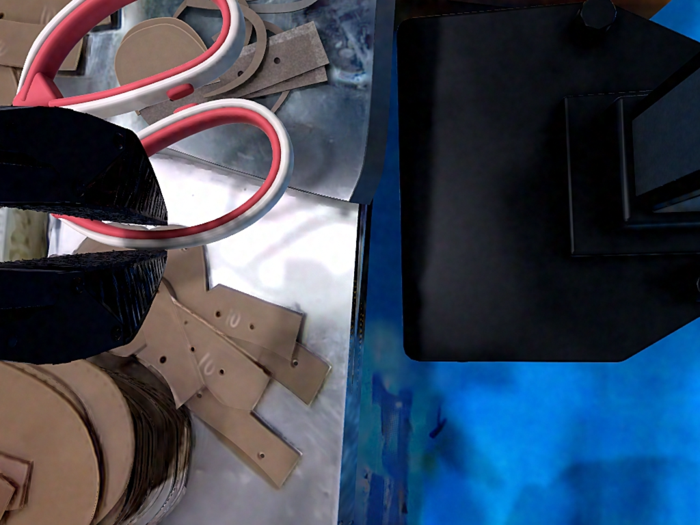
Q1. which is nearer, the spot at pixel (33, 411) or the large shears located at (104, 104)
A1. large shears located at (104, 104)

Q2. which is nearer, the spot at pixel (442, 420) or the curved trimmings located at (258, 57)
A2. curved trimmings located at (258, 57)

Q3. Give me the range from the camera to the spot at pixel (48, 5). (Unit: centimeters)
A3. 35.7

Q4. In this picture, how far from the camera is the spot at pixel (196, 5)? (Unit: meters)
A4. 0.340

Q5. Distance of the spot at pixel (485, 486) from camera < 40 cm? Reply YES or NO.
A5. NO

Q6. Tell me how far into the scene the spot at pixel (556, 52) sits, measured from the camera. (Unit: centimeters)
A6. 77.3

